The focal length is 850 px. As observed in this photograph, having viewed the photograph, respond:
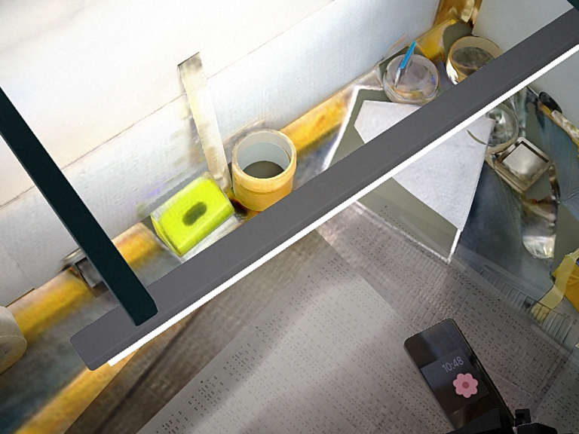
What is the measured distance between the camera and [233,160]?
3.701 feet

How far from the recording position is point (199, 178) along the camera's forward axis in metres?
1.116

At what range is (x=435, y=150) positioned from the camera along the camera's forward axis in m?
1.214

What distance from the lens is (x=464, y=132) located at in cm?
121.8

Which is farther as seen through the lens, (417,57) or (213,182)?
(417,57)

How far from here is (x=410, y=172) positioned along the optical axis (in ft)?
3.960

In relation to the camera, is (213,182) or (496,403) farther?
(213,182)

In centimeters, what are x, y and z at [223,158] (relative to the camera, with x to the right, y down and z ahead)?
(-8.8, -7.8, 112.9)

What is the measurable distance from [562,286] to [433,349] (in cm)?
20.0

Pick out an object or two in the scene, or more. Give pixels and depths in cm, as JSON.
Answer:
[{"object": "yellow tape roll", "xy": [268, 186], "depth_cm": 112.0}, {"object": "pale ruler", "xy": [198, 90], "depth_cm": 99.5}]

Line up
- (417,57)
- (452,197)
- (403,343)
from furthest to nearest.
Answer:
(417,57), (452,197), (403,343)

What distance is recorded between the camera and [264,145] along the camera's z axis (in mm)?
1176

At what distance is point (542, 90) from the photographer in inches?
49.37

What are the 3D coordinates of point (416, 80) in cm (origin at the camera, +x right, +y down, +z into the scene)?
(19.0, -20.5, 127.0)

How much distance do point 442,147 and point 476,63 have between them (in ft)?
0.541

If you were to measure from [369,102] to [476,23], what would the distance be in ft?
0.701

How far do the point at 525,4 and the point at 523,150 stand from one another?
0.205 m

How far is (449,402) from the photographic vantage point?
1.052 metres
